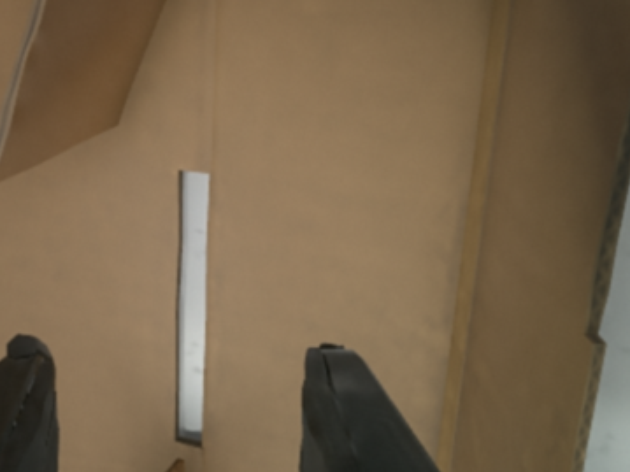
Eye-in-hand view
the depth at the surface at [520, 120]? I need it in cm.
Answer:
15.1 cm
What's the camera's distance to the surface at [271, 200]? I need it in cm.
Answer:
18.1 cm
Estimate the camera's range to the surface at [306, 297]. I need it in cm.
Answer:
18.4 cm
Of the surface at [490, 37] and the surface at [571, 388], which sits deeper in the scene?
Answer:
The surface at [490, 37]
Which is the far one, the surface at [271, 34] or the surface at [227, 416]?
Answer:
The surface at [227, 416]
